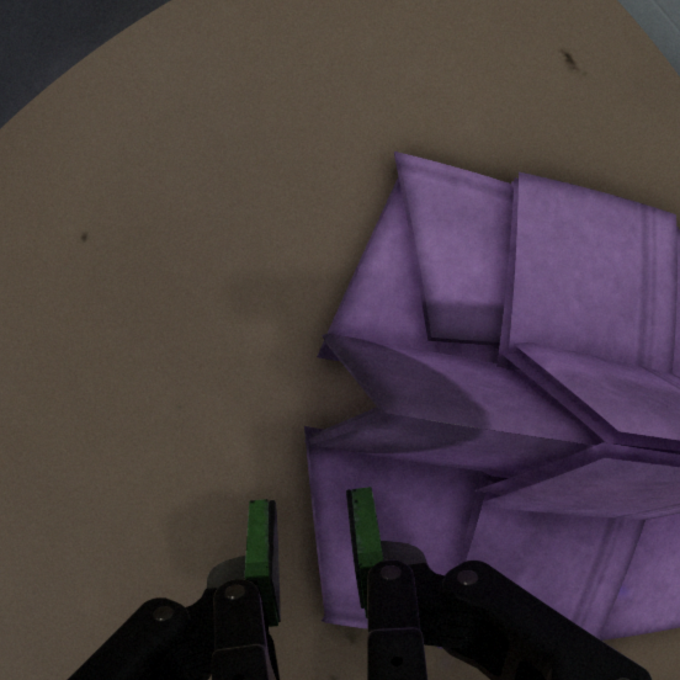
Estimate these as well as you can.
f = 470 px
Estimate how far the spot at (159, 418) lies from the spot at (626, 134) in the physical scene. Approx. 0.246 metres
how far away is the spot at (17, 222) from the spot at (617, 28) Approx. 0.320 metres
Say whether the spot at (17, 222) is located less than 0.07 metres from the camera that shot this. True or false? False
